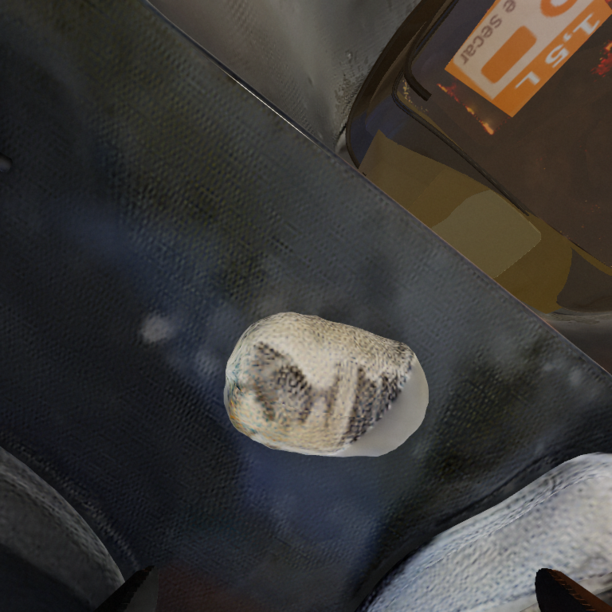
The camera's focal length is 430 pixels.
> Is my hand nearer to pixel (452, 570) or to pixel (344, 29)?
pixel (452, 570)
> Moving forward 2 cm along where it's aimed, does the hand stay short of pixel (21, 541)? (yes/no)
yes
> By how much, and which way, is pixel (21, 541) off to the side of the gripper (centimeters)? Roughly is fine.
left 8
